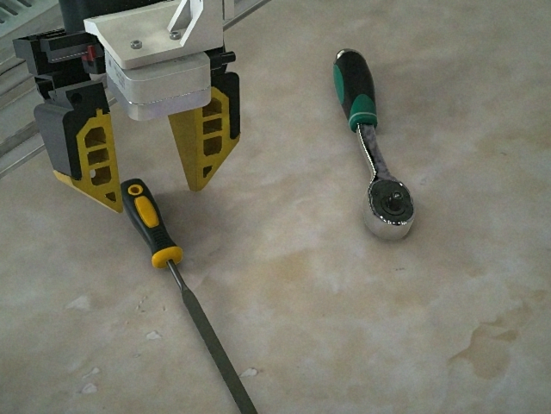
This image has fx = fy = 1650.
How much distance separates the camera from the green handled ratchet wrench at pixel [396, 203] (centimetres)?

92.1

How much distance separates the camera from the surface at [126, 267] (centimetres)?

89.8

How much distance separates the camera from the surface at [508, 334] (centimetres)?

88.8

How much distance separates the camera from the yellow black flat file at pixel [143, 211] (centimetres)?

90.8

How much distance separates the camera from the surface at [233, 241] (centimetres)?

91.9

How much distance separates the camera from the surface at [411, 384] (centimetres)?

85.7

